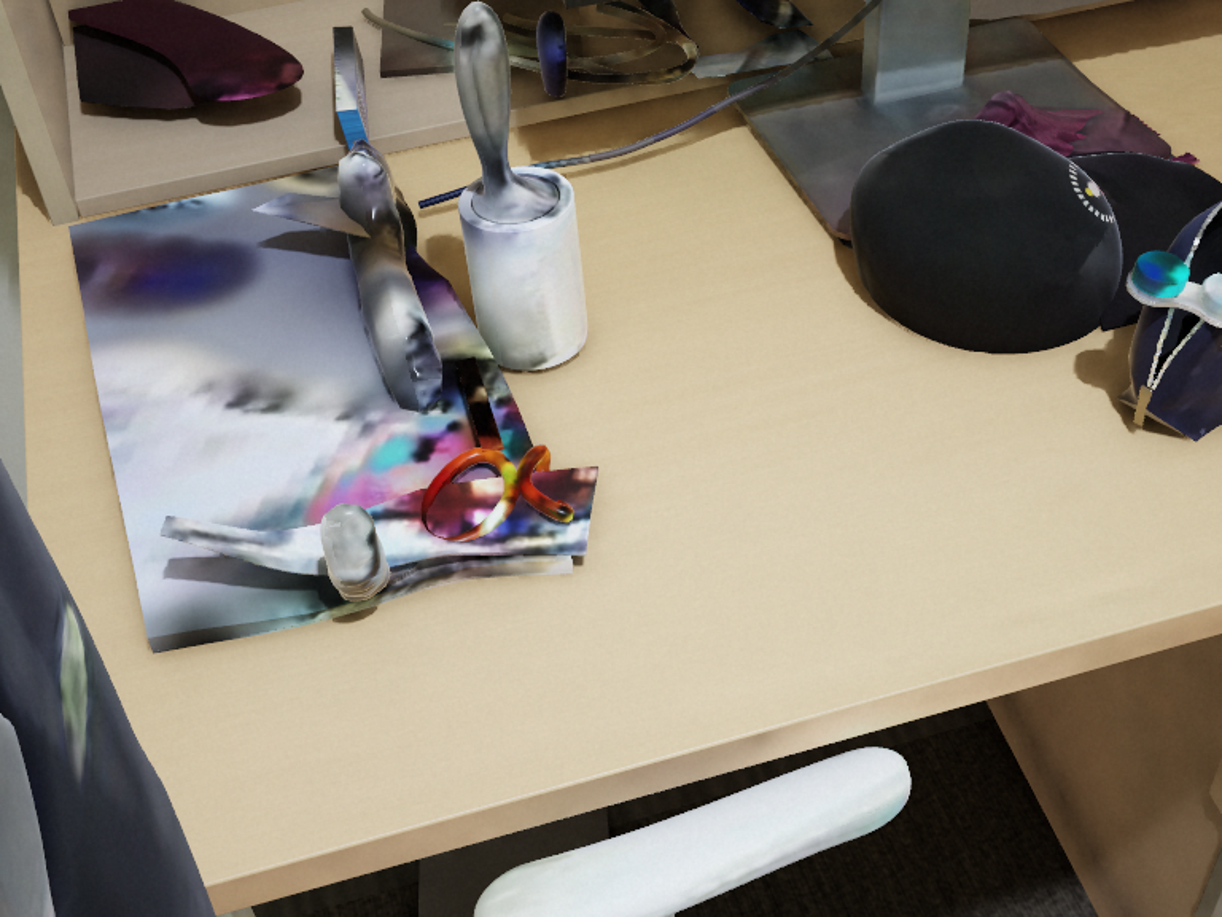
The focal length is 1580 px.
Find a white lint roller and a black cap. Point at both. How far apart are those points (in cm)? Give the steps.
White lint roller: pixel (524, 217), depth: about 89.0 cm
Black cap: pixel (976, 263), depth: about 91.2 cm
Difference in the image plane: about 26.1 cm
Depth difference = 91.2 - 89.0 = 2.2 cm
Straight-line distance = sqrt(difference in the image plane^2 + depth difference^2) = sqrt(26.1^2 + 2.2^2) = 26.2 cm
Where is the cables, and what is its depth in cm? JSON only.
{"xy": [662, 27], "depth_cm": 114.9}
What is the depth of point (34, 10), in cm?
113.4
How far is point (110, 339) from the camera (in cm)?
97.2
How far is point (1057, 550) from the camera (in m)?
0.836
